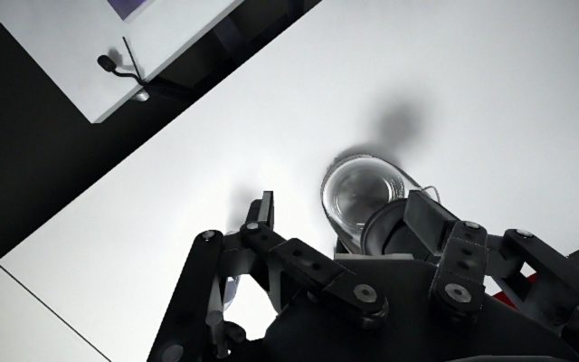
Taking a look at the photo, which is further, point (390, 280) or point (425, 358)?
point (390, 280)

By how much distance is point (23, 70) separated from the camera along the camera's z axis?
111.4 cm

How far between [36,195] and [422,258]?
70.44 inches

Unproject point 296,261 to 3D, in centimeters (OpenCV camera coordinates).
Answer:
(0.2, 2.7, 8.1)

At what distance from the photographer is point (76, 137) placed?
1191 millimetres

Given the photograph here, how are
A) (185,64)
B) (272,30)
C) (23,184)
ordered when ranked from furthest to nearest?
1. (23,184)
2. (185,64)
3. (272,30)

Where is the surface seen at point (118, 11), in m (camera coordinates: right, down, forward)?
(-0.282, -0.279, 0.393)

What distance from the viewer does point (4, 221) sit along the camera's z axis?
51.12 inches

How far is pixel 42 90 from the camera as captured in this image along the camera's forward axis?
3.729ft

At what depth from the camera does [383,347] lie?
6.0 centimetres

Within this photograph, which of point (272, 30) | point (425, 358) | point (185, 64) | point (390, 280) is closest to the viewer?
point (425, 358)

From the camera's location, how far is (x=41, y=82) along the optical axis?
1128 mm

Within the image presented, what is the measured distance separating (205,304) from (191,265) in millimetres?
19

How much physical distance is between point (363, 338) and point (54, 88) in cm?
163.3

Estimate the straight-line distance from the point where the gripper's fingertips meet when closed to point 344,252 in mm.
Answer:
305

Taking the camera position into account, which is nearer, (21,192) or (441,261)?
(441,261)

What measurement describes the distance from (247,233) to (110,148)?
1425mm

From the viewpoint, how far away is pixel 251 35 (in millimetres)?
1085

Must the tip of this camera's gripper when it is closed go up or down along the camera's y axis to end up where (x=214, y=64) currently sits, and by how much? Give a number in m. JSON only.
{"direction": "up", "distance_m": 0.553}

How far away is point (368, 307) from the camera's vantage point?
2.45 inches

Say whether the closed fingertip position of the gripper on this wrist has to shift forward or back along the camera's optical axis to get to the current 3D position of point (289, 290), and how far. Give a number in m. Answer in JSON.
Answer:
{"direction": "back", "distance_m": 0.072}

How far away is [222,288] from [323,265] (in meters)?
0.050

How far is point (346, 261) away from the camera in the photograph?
3.51 inches

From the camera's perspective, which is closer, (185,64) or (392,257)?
(392,257)

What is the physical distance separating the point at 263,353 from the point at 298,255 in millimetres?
31

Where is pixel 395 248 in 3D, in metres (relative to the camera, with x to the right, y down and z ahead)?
(0.128, 0.081, 0.287)

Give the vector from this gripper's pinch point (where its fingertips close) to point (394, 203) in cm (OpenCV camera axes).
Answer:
(9.2, 1.6, 11.7)
